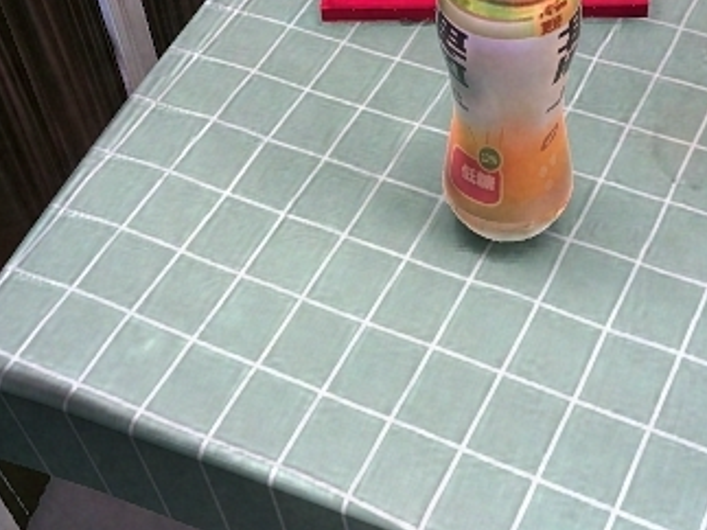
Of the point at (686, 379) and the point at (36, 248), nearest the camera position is the point at (686, 379).
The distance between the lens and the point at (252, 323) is 65 cm.
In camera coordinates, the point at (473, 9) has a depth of 54 cm.
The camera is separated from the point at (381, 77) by 76 cm.
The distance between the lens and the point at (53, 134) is 132 cm.
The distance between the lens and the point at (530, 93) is 57 cm.
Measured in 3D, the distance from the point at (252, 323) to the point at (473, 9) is 21 cm.
